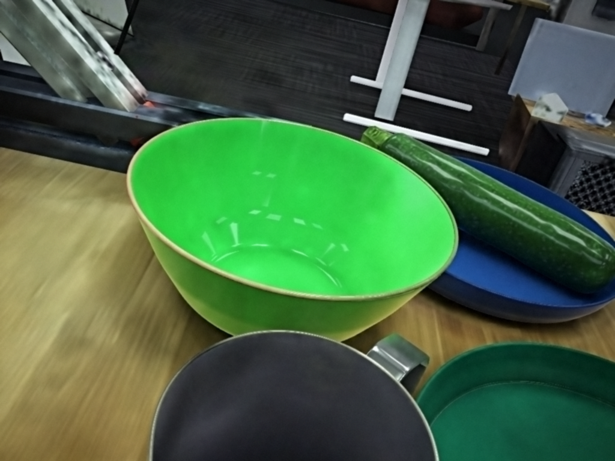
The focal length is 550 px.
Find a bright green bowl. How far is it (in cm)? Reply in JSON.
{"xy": [241, 254], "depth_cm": 32.3}
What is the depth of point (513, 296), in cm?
34.7
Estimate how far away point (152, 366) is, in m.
0.246
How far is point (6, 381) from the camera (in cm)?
22.4
